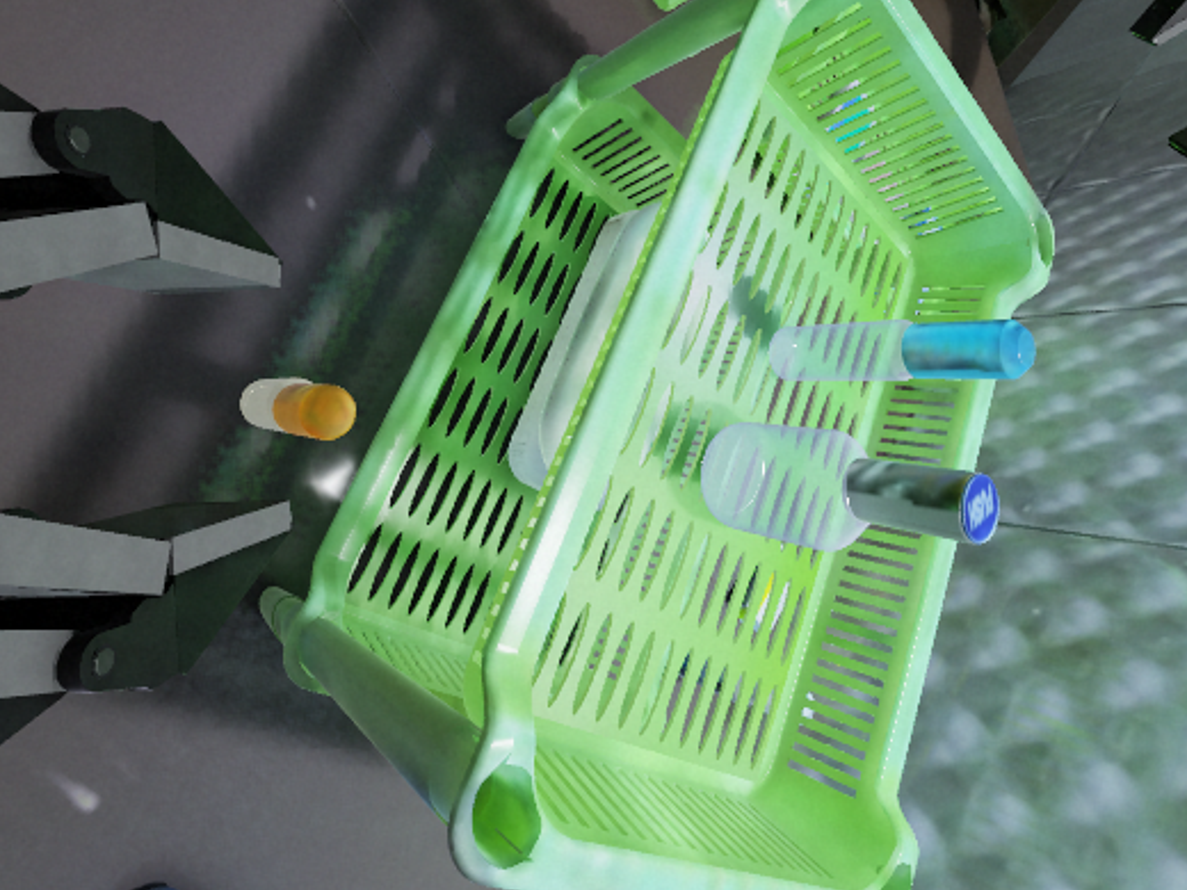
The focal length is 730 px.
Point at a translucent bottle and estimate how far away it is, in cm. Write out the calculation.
Position in the image: (765, 466)
Edges: (781, 540), (791, 427)
Size in pixels = √((791 - 781)² + (540 - 427)²) = 113 px
True size ≈ 3.9 cm
Depth = focal length × true size / size in pixels = 730 × 3.9 / 113 = 25.2 cm
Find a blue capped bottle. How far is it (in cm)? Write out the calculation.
Position in the image: (820, 348)
Edges: (841, 324), (841, 381)
Size in pixels = 381 - 324 = 57 px
True size ≈ 2.1 cm
Depth = focal length × true size / size in pixels = 730 × 2.1 / 57 = 26.9 cm
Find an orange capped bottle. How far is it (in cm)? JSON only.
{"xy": [252, 405], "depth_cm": 29.9}
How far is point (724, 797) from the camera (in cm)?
27.2
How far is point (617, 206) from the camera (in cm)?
42.5
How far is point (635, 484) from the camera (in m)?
0.255
